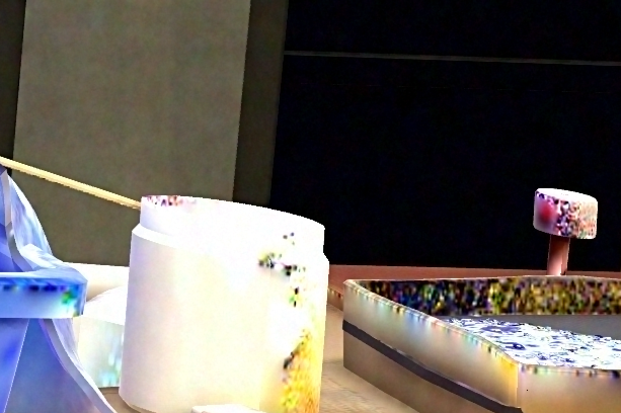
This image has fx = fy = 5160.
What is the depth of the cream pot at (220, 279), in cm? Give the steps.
Actual span ~ 7.1 cm
Edges: (126, 305), (325, 322)
Span in the image = sqrt((325 - 126)**2 + (322 - 305)**2) = 200 px
Depth = focal length * actual span / span in the image = 5160 * 7.1 / 200 = 183.2 cm
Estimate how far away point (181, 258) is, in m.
1.809
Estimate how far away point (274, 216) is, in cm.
186.5
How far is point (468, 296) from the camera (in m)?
1.971
